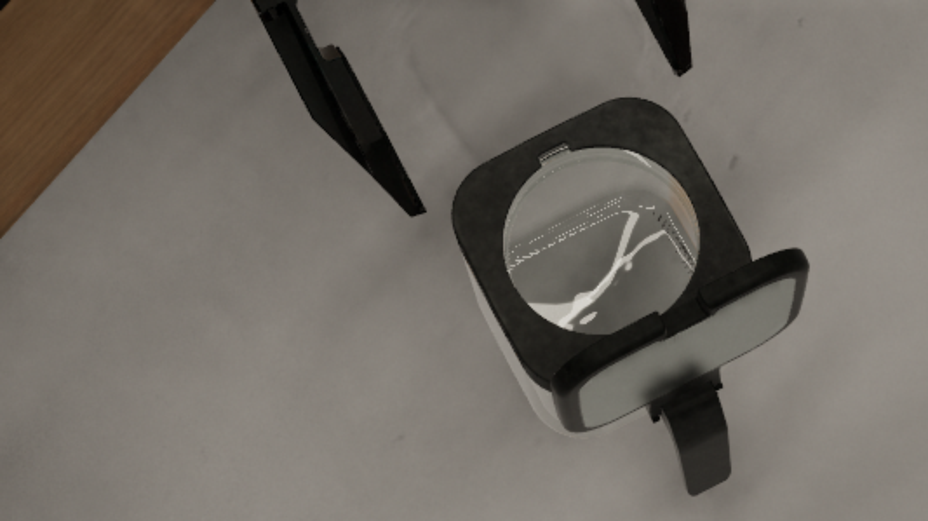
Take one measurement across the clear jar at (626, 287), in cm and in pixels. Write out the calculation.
True size ≈ 9.5 cm
Endpoints: (499, 155), (722, 387)
Size in the image = √((722 - 499)² + (387 - 155)²) = 322 px
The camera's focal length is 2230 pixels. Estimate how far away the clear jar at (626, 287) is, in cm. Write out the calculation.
Depth = focal length · true size / size in the image = 2230 · 9.5 / 322 = 65.8 cm
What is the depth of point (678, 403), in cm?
63.3
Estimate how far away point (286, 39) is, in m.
0.614
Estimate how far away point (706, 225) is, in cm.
64.8
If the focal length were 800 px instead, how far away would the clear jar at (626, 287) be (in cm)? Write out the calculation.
Depth = focal length · true size / size in the image = 800 · 9.5 / 322 = 23.6 cm
